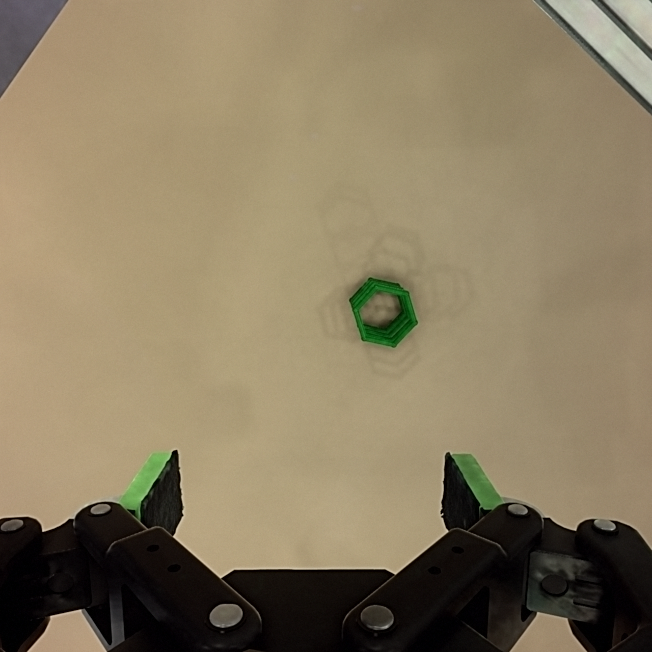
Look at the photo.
[request] Give me the depth of point (605, 172). [cm]
[reply] 33.5 cm
[request] From where this photo was taken, how far away is point (277, 410) (cm)?
[reply] 36.1 cm
[request] Measure how far point (57, 576) and point (190, 185) are from each other. [cm]
[reply] 25.1 cm
[request] Is it more than 20 cm from the camera to the spring @ (359, 300)?
[reply] yes
[request] Looking at this photo, would you say point (84, 9) is nearer to the camera than point (155, 646)?
[reply] no
